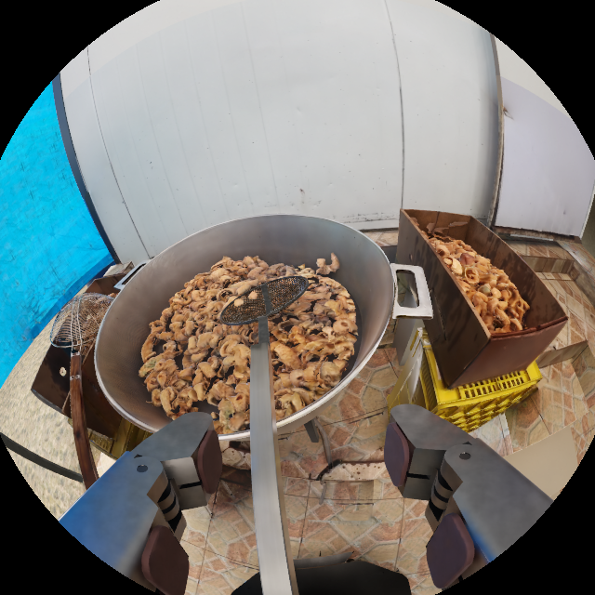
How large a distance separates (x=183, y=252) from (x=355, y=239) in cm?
47.6

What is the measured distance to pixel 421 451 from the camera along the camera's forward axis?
2.70 inches

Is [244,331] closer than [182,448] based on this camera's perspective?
No

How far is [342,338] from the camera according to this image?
391mm

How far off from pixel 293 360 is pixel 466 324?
1.004ft

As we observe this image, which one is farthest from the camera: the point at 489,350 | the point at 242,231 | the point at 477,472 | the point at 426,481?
the point at 242,231

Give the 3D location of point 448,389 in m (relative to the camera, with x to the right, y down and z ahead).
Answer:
(0.300, 0.182, 0.353)

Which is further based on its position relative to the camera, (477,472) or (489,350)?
(489,350)

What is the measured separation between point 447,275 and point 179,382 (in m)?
0.549

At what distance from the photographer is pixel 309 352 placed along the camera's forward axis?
1.332ft

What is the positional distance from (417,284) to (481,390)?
30.4 centimetres

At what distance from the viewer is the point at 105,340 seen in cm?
33.7

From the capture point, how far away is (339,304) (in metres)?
0.451

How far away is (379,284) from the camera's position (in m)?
0.387

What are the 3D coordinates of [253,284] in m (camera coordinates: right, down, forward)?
(-0.108, -0.033, 0.543)

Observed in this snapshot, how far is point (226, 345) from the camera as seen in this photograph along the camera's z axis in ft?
1.328

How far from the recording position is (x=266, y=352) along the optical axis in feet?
0.826
